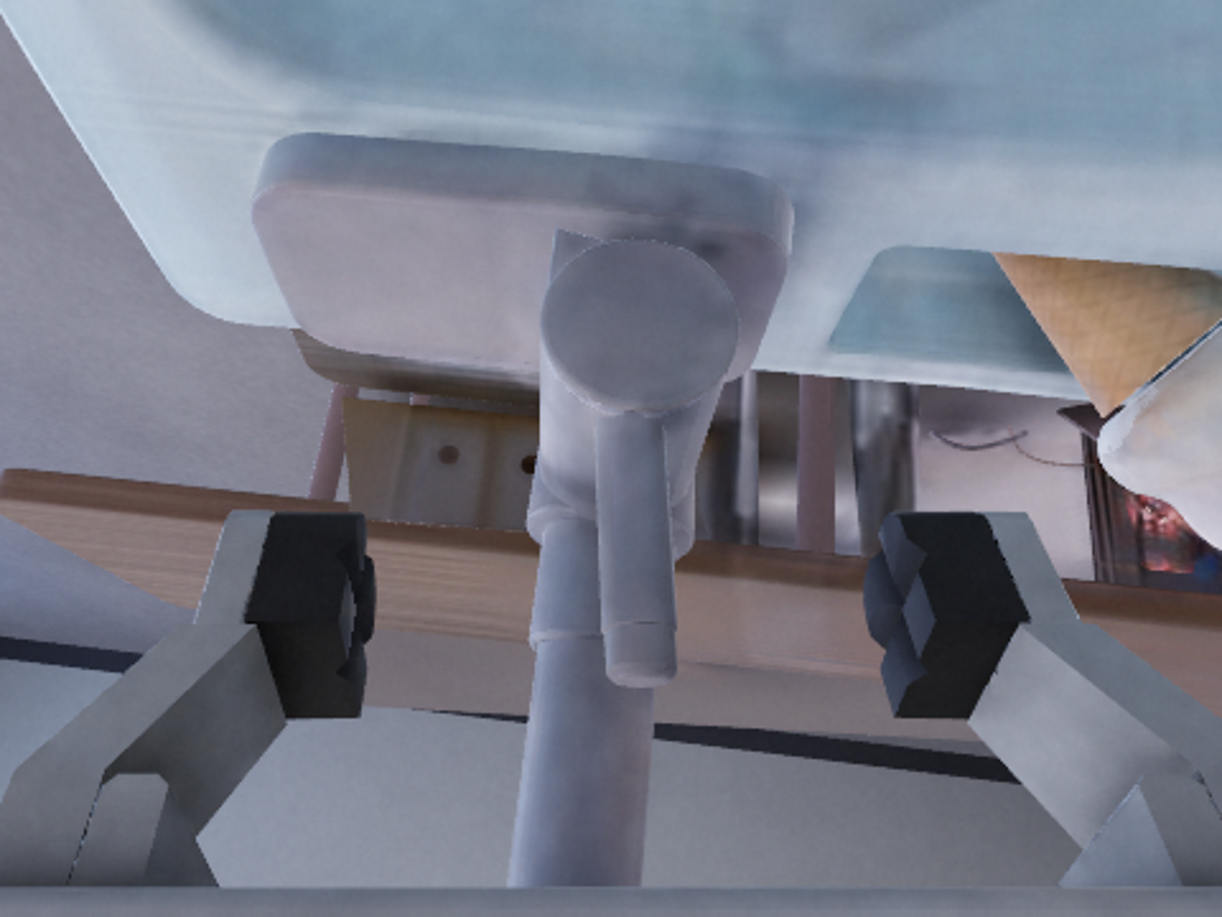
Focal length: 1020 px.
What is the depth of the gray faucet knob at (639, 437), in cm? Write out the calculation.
Actual size ≈ 5.6 cm
Endpoints: (639, 239), (639, 687)
Apparent size = 687 - 239 = 448 px
Distance from the camera = focal length × actual size / apparent size = 1020 × 5.6 / 448 = 12.8 cm
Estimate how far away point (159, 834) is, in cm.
8.5
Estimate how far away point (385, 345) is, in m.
0.197
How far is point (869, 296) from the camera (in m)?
0.206
